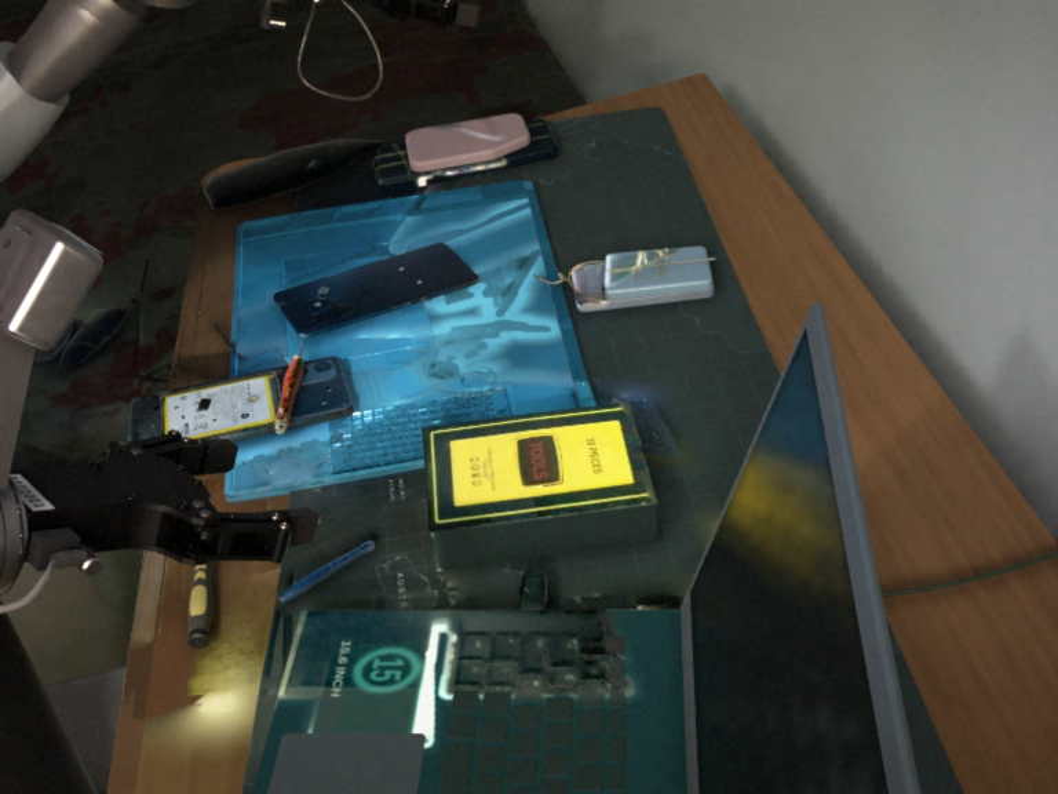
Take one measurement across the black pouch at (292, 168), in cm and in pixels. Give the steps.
Real size ≈ 18.9 cm
Endpoints: (208, 197), (377, 140)
Size in the image = √((377 - 208)² + (197 - 140)²) = 178 px
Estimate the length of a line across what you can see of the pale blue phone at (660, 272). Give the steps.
Real size ≈ 9.1 cm
Endpoints: (603, 277), (710, 268)
Size in the image = √((710 - 603)² + (277 - 268)²) = 107 px
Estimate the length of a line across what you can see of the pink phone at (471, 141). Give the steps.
Real size ≈ 12.4 cm
Endpoints: (407, 152), (528, 132)
Size in the image = √((528 - 407)² + (152 - 132)²) = 123 px
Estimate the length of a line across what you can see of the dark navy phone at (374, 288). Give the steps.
Real size ≈ 16.7 cm
Endpoints: (285, 317), (462, 261)
Size in the image = √((462 - 285)² + (317 - 261)²) = 186 px
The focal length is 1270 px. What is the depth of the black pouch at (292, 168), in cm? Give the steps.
Depth = focal length × real size / size in the image = 1270 × 18.9 / 178 = 134.8 cm
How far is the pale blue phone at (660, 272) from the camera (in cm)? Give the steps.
Depth = focal length × real size / size in the image = 1270 × 9.1 / 107 = 108.0 cm
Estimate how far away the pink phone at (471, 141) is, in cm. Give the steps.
Depth = focal length × real size / size in the image = 1270 × 12.4 / 123 = 128.0 cm
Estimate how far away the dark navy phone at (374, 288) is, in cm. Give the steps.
Depth = focal length × real size / size in the image = 1270 × 16.7 / 186 = 114.0 cm
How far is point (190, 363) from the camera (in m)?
1.062
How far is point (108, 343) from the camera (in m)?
1.741
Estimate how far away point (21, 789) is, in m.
1.188
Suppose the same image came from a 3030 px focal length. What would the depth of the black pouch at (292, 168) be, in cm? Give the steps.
Depth = focal length × real size / size in the image = 3030 × 18.9 / 178 = 321.7 cm
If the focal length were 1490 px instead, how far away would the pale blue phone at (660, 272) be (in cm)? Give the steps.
Depth = focal length × real size / size in the image = 1490 × 9.1 / 107 = 126.7 cm
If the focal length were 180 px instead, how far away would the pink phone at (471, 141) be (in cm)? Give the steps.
Depth = focal length × real size / size in the image = 180 × 12.4 / 123 = 18.1 cm
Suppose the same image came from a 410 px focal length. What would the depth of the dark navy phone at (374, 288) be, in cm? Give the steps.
Depth = focal length × real size / size in the image = 410 × 16.7 / 186 = 36.8 cm
